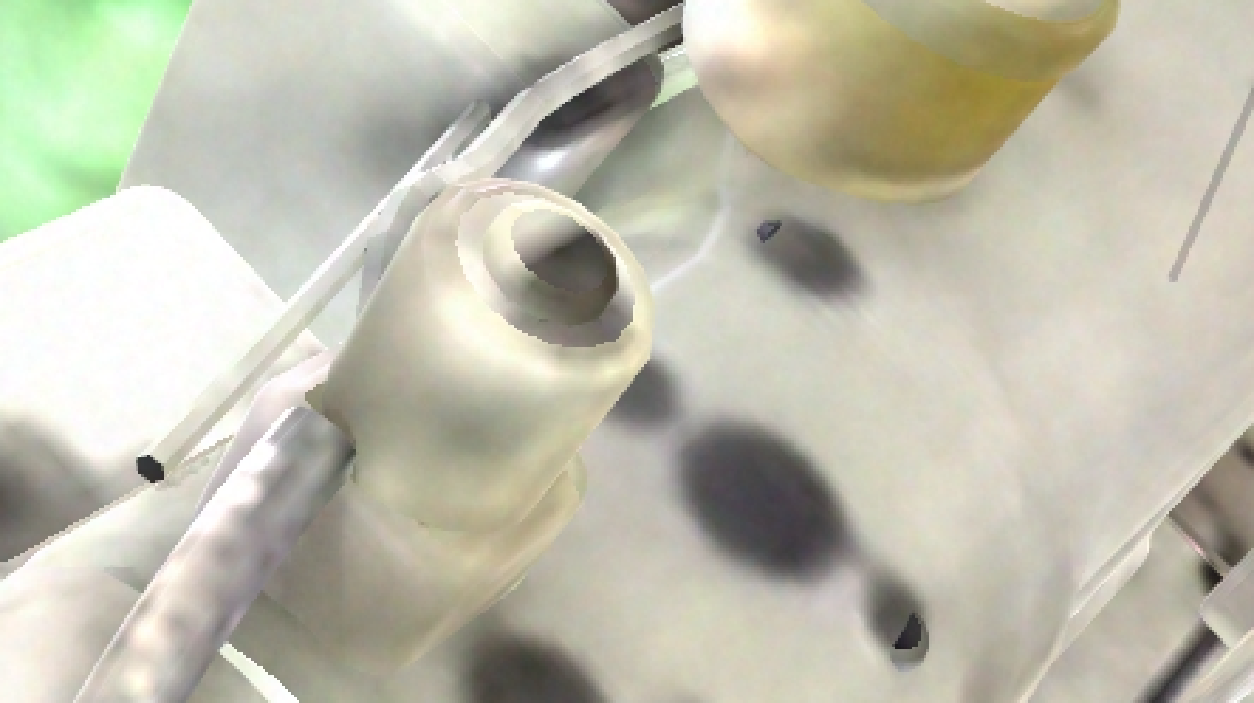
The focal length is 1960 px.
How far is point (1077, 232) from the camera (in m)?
0.232
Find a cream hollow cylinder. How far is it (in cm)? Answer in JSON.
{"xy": [563, 317], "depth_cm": 13.2}
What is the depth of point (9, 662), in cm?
15.4
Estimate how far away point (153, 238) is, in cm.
22.0
